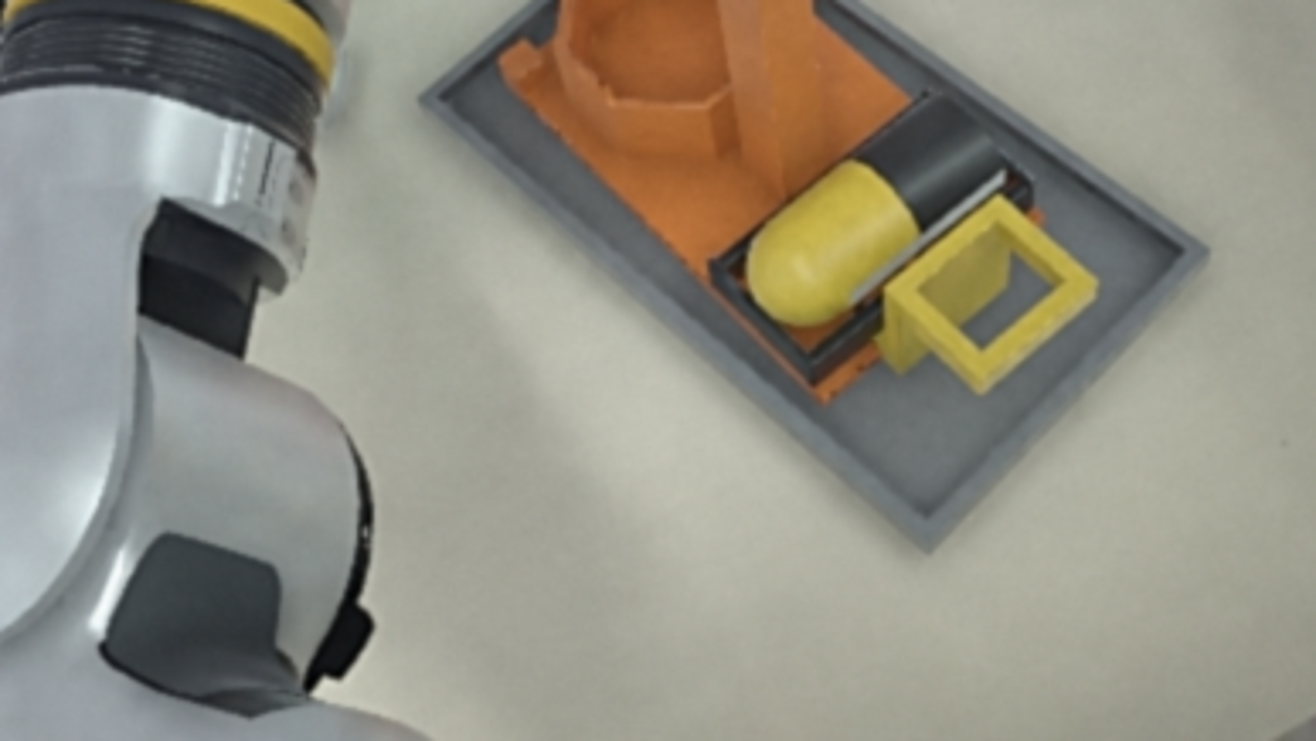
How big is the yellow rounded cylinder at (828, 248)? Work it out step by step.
True size ≈ 5.0 cm
Edges: (762, 304), (894, 193)
Size in pixels = √((894 - 762)² + (304 - 193)²) = 172 px
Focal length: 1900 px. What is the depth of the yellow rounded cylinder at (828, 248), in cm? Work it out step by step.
Distance from the camera = focal length · true size / size in pixels = 1900 · 5.0 / 172 = 55.2 cm
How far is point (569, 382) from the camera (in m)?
0.585
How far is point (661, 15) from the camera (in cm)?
64.3
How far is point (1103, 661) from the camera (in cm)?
51.6
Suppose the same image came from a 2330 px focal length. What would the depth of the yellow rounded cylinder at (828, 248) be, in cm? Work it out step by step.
Distance from the camera = focal length · true size / size in pixels = 2330 · 5.0 / 172 = 67.7 cm
